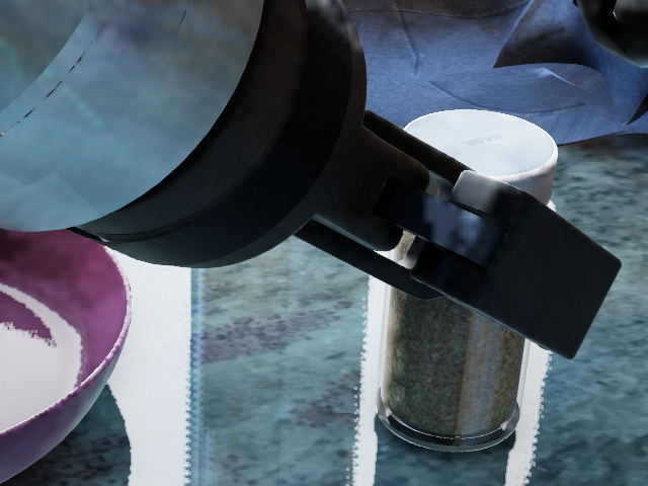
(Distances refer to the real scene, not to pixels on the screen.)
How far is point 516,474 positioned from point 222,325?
0.387 feet

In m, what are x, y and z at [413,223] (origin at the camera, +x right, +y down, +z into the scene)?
(0.019, -0.004, 0.348)

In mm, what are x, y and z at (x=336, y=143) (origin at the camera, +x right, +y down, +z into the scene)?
(3, -21, 332)

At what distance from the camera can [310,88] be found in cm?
31.9

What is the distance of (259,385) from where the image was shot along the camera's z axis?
49.5 centimetres

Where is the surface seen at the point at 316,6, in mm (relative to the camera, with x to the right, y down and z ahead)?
(-2, -48, 325)

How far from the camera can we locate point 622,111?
714 millimetres

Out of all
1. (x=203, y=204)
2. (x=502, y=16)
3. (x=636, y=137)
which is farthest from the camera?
(x=502, y=16)

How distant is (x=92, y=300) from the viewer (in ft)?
1.672

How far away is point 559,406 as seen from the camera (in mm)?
494

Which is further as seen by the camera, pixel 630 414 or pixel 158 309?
pixel 158 309

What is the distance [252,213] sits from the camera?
0.325m

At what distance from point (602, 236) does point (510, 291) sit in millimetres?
270

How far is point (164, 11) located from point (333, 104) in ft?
0.219

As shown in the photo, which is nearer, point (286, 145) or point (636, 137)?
point (286, 145)

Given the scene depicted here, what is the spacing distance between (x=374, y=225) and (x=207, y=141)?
0.060 m

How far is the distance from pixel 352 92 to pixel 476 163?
4.06 inches

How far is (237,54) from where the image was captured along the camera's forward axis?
28.7cm

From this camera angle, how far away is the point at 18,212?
289mm

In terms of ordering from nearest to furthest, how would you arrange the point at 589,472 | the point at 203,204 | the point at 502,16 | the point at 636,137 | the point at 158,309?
the point at 203,204 < the point at 589,472 < the point at 158,309 < the point at 636,137 < the point at 502,16

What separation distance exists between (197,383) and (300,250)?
9.9cm

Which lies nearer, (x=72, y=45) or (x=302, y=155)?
(x=72, y=45)

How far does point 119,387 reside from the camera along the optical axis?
489 millimetres
